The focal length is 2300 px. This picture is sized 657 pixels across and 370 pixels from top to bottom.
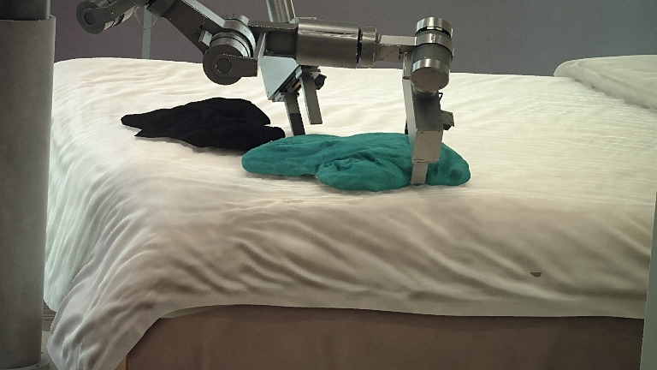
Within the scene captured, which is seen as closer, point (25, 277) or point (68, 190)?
point (25, 277)

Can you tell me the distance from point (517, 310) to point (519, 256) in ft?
0.281

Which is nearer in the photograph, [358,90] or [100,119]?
[100,119]

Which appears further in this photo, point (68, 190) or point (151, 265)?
point (68, 190)

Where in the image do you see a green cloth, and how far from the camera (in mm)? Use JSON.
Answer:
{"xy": [367, 163], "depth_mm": 3775}

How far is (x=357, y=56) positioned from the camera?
3563 mm

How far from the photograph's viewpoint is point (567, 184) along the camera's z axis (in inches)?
154.44

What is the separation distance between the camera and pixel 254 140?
400.9cm

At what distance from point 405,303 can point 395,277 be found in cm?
4.5

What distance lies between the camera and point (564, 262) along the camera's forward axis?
367.9cm

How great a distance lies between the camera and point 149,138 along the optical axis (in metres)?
4.030

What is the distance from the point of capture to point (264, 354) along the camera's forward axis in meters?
3.572

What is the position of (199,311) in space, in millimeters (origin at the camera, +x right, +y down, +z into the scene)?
(-199, 195, 3554)

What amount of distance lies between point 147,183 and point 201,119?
391 mm

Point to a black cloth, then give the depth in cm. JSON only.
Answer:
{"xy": [204, 121], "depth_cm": 405.0}

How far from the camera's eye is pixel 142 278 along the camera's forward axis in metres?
3.502

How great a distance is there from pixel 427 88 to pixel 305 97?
54.7 cm

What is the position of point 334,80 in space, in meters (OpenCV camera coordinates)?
(0.012, -0.223, 4.942)

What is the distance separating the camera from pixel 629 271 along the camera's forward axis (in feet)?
12.138
